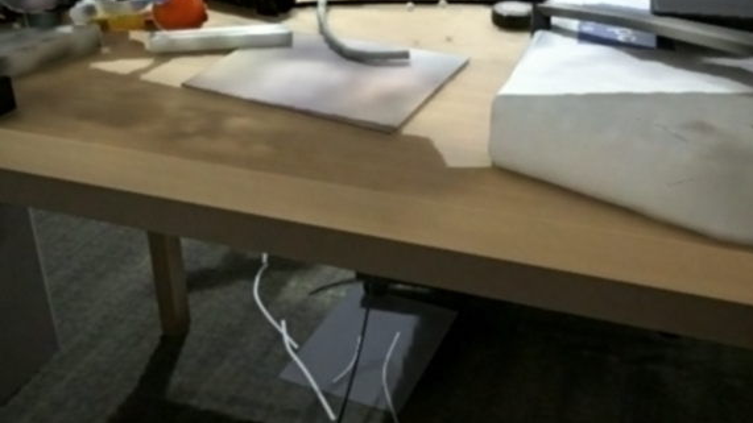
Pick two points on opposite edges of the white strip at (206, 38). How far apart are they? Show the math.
Real size ~ 9.3 cm
Endpoints: (149, 42), (292, 33)
Size in the image = sqrt((292 - 149)**2 + (42 - 33)**2) = 143 px
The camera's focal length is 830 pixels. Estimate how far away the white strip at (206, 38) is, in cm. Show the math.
Distance = focal length * real size / size in the image = 830 * 9.3 / 143 = 54.0 cm
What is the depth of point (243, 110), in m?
0.464
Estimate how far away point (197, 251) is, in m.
1.696
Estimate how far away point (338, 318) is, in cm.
150.1
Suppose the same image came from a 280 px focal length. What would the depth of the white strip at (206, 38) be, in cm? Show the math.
Distance = focal length * real size / size in the image = 280 * 9.3 / 143 = 18.2 cm
